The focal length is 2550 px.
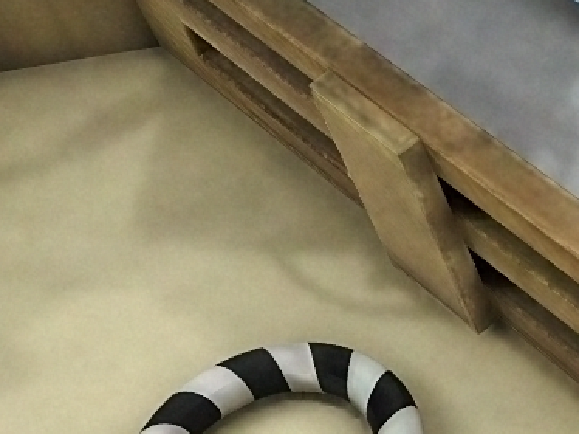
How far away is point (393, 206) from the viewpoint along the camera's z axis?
0.483m

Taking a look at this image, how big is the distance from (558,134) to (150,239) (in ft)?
0.292

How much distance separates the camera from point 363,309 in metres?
0.507

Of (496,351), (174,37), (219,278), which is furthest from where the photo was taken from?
(174,37)

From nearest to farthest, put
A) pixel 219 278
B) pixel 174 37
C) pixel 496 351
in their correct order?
pixel 496 351 → pixel 219 278 → pixel 174 37

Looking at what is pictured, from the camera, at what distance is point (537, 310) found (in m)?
0.476

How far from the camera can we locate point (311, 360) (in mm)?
489

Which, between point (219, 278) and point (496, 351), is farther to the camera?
point (219, 278)

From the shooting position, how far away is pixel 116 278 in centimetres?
53.7

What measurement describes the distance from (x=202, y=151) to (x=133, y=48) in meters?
0.043

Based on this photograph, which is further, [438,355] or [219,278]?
[219,278]

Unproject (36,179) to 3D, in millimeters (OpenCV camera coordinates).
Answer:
(-56, -8, 568)

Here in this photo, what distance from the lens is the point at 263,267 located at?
20.66 inches

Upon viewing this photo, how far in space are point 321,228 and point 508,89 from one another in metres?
0.052

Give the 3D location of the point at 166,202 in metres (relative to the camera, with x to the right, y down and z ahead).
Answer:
(-0.026, -0.003, 0.548)

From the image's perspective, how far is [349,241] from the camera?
0.522 m

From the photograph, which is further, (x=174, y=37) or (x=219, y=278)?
(x=174, y=37)

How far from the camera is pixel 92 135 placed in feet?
1.877

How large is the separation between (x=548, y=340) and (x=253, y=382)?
2.34 inches

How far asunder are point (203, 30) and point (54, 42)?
60 mm

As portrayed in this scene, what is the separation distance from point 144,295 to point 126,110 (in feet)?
0.195

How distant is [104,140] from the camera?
0.570m

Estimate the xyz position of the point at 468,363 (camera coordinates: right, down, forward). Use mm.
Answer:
(34, 28, 488)
